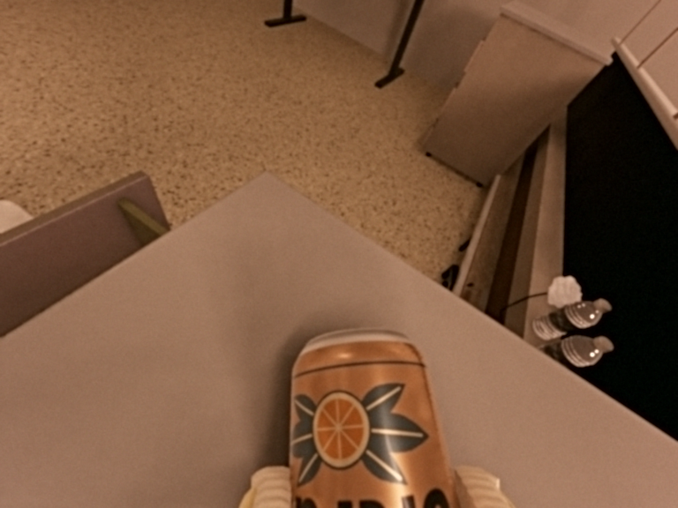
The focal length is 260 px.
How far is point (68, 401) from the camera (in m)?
0.12
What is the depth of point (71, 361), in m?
0.13
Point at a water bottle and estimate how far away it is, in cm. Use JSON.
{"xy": [564, 318], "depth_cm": 67.2}
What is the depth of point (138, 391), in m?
0.13
